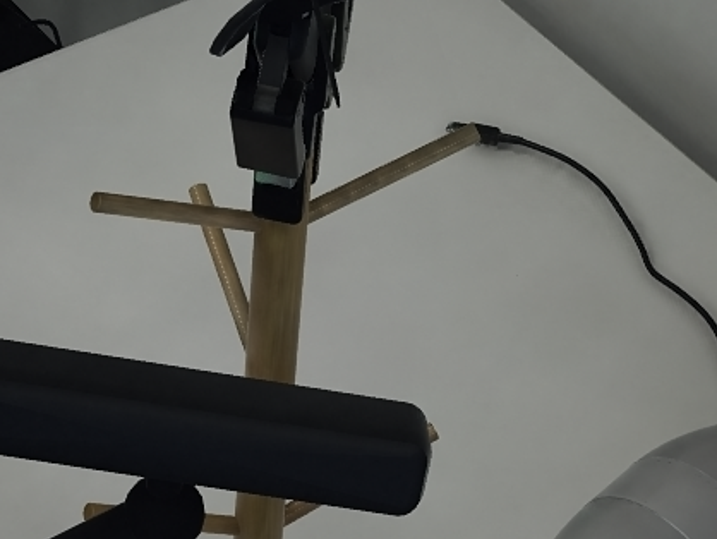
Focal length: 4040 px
<question>For the black cable at 489,131 and the wooden holder at 256,316, how much farther from the camera is the first?</question>
<answer>0.64 metres.</answer>
<question>Find the depth of the surface at 28,72.</question>
<answer>2.43 metres.</answer>
<question>I'm wondering how far the black cable at 489,131 is from the surface at 530,119.</question>
<answer>0.04 metres.</answer>
